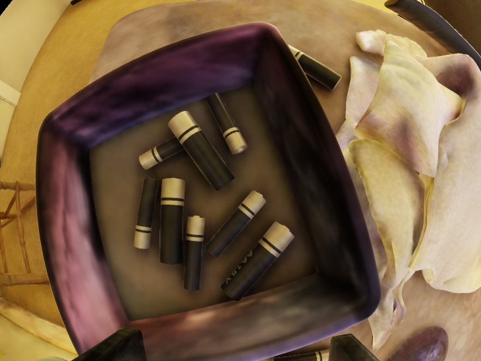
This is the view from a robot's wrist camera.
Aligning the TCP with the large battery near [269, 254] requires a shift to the right.
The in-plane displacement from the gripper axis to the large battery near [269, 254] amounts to 0.015 metres to the right and 0.032 metres up.
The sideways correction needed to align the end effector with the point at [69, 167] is 0.122 metres to the left.
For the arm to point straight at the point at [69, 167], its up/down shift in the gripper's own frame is 0.083 metres up.
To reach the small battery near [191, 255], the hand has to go left.
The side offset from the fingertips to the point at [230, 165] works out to 0.008 metres to the left.
